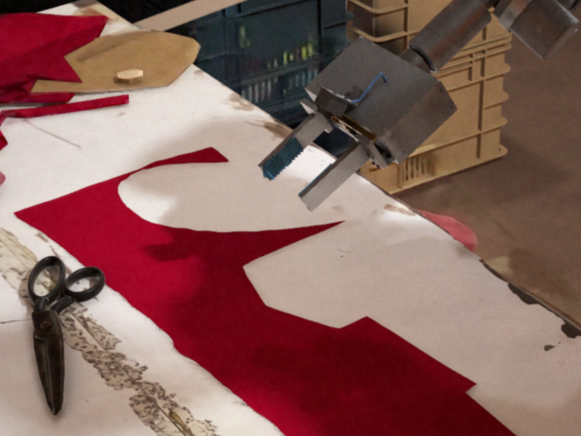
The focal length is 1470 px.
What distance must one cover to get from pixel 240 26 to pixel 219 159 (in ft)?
3.999

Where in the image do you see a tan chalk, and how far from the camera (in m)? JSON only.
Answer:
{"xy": [133, 73], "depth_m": 1.989}

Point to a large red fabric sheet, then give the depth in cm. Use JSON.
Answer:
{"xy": [207, 282], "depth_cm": 154.9}

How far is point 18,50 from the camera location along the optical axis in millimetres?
2065

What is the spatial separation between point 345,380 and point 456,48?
1.200ft

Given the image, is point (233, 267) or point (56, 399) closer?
point (56, 399)

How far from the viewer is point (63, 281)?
1.537m

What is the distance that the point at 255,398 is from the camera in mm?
1370

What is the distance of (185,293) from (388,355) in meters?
0.236

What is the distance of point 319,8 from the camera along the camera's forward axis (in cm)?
305.4

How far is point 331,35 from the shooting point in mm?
3112

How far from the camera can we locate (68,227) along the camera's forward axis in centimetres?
165.5

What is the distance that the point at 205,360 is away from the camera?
1.425m

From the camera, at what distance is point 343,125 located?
1493 mm

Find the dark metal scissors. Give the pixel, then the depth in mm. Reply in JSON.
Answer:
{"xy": [49, 367], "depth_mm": 1406}

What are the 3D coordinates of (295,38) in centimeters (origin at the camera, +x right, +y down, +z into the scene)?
(1.0, -37.5, 306.2)

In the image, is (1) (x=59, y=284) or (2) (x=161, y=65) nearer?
(1) (x=59, y=284)

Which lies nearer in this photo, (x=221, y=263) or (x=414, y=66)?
(x=414, y=66)

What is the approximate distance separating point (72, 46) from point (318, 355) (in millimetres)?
809

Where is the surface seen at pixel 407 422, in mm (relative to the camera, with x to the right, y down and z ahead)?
(106, 186, 1334)

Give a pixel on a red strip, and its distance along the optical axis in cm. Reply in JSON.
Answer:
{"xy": [94, 105], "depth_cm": 192.7}
